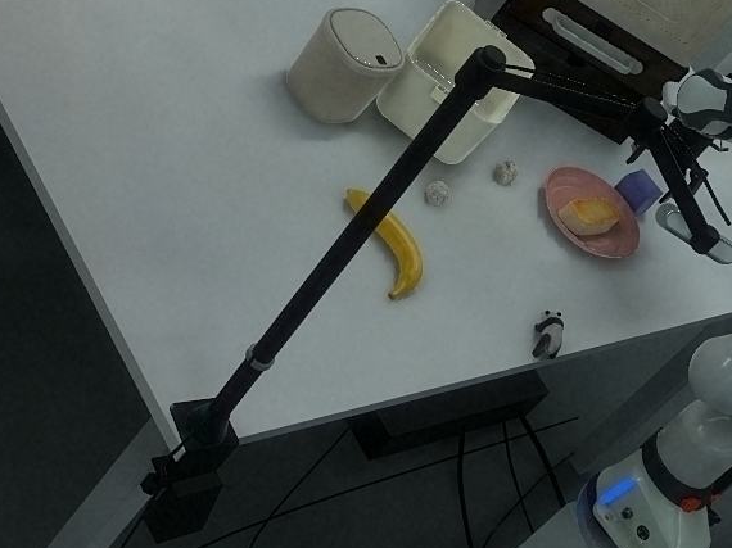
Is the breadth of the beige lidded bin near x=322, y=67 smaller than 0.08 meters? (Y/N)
N
